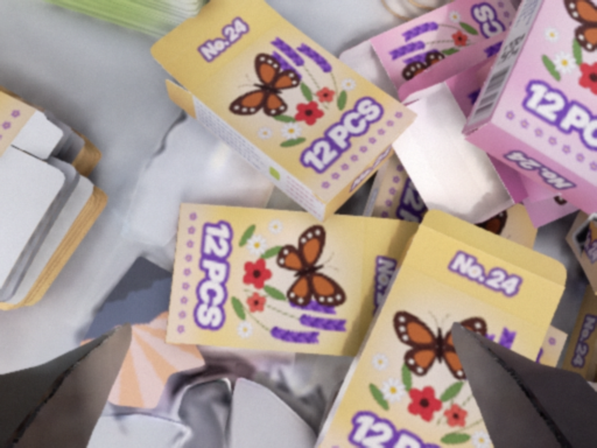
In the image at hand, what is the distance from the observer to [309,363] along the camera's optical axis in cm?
26.6

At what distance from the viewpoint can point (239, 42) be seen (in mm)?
262

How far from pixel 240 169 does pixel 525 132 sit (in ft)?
0.46

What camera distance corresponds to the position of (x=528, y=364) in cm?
9.4

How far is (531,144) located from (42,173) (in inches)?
7.82

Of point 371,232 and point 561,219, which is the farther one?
point 561,219

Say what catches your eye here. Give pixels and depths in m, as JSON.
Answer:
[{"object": "yellow box", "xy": [296, 133], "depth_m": 0.242}]

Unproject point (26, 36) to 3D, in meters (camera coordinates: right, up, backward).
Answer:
(-0.141, 0.097, -0.267)

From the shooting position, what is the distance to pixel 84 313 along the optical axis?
253 mm

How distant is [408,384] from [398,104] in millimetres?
129

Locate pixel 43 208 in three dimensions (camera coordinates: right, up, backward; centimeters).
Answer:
(-10.5, 0.7, -21.4)

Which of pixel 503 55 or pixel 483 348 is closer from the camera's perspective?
pixel 483 348

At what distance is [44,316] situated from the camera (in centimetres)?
25.0

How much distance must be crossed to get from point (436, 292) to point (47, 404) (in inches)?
6.75

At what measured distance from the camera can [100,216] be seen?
260 millimetres

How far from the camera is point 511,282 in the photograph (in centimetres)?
22.0

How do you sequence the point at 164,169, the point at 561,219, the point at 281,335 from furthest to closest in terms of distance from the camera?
the point at 561,219
the point at 164,169
the point at 281,335

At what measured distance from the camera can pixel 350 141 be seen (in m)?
0.24
